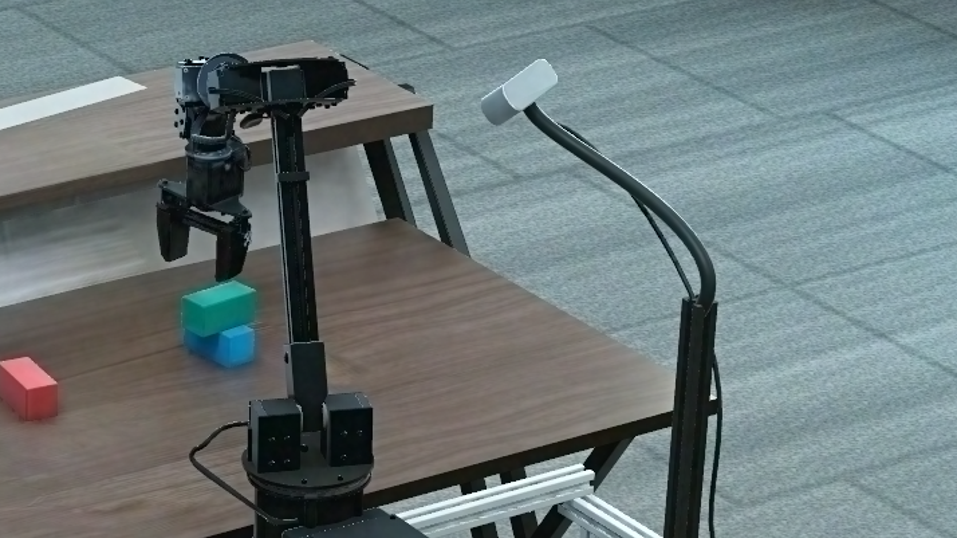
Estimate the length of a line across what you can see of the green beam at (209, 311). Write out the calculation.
Physical size ≈ 6.7 cm
Edge pixels: (181, 320), (255, 297)
Size in pixels = √((255 - 181)² + (320 - 297)²) = 77 px
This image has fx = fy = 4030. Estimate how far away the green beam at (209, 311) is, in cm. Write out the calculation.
Depth = focal length × physical size / size in pixels = 4030 × 6.7 / 77 = 350.7 cm
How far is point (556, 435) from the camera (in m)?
3.346
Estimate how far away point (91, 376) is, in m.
3.409
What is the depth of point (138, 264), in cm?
361.8
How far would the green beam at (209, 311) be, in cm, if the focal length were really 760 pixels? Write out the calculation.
Depth = focal length × physical size / size in pixels = 760 × 6.7 / 77 = 66.1 cm
